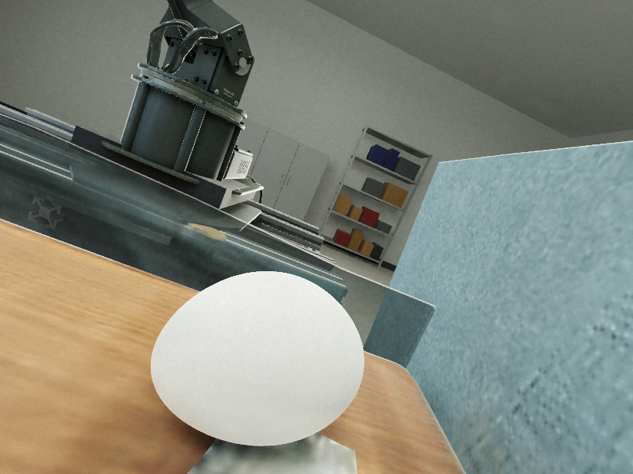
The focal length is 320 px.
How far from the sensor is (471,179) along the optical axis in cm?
20.2

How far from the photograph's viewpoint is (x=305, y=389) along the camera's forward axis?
67mm

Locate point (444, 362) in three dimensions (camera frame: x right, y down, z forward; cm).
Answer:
(6.7, 6.6, 16.6)

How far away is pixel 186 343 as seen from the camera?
0.07 m

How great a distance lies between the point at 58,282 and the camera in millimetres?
115

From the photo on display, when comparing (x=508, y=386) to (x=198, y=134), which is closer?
(x=508, y=386)

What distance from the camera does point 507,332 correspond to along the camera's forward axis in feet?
0.44

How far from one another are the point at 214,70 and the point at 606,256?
11.27 inches

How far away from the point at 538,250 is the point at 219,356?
133 millimetres

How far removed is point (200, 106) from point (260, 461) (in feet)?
0.86

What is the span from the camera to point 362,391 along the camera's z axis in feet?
0.42

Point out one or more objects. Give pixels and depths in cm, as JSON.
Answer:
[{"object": "white egg", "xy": [228, 360], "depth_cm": 6.3}]

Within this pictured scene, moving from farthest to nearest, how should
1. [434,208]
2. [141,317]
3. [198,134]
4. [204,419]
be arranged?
[198,134], [434,208], [141,317], [204,419]

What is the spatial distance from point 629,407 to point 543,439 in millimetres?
30

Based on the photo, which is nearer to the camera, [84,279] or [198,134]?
[84,279]

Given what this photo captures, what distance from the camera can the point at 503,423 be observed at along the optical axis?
120 millimetres

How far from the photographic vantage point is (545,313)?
0.388 feet

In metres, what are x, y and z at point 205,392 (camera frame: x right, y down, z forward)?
(-0.021, 0.030, 0.062)
